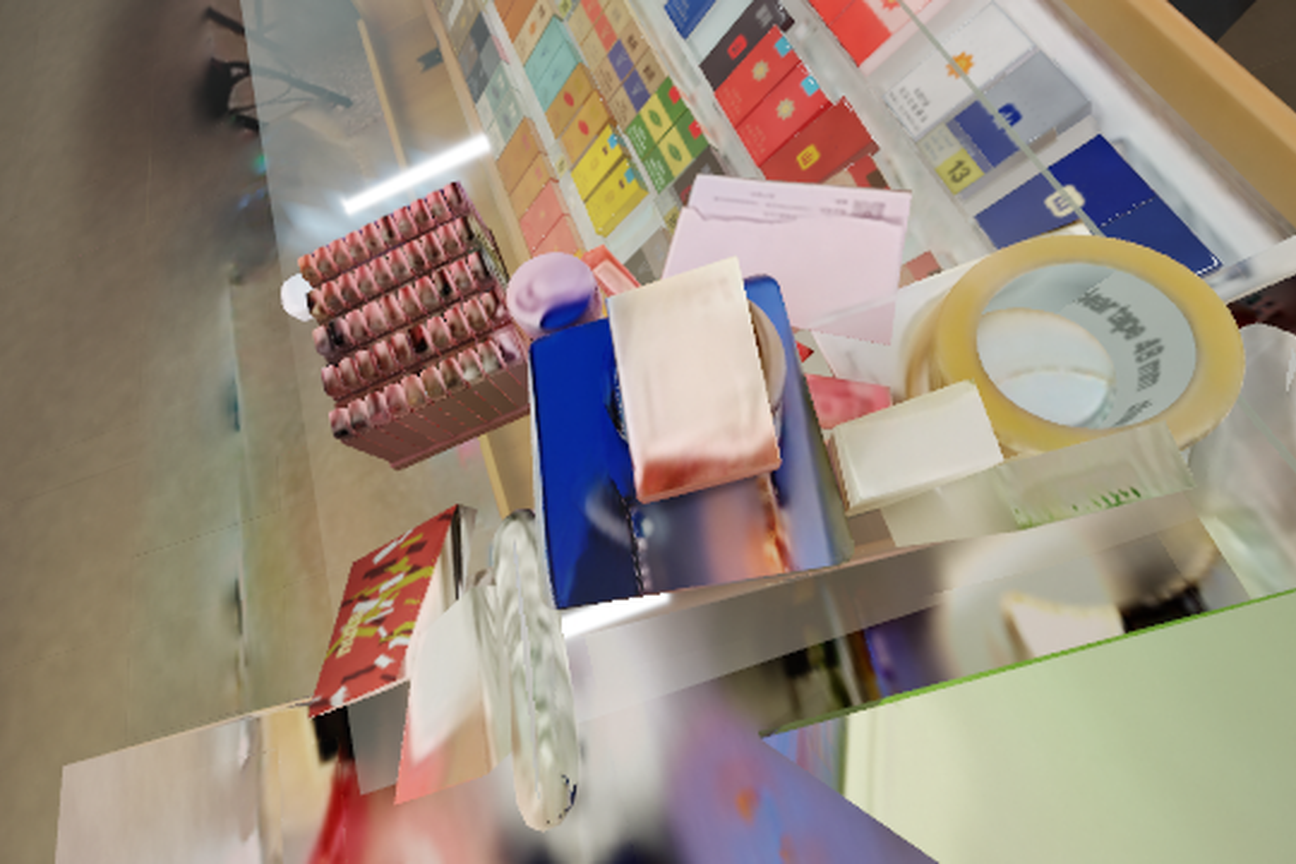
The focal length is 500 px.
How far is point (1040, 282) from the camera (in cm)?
23.8
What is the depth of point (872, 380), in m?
0.269
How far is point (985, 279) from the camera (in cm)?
23.1
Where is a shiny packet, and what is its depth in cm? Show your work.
Location: (550, 762)
Opposite edges: (509, 672), (568, 667)
Size in pixels = sqrt((568 - 509)^2 + (672 - 667)^2) = 59 px
True size: about 3.0 cm
Depth = focal length * true size / size in pixels = 500 * 3.0 / 59 = 25.4 cm
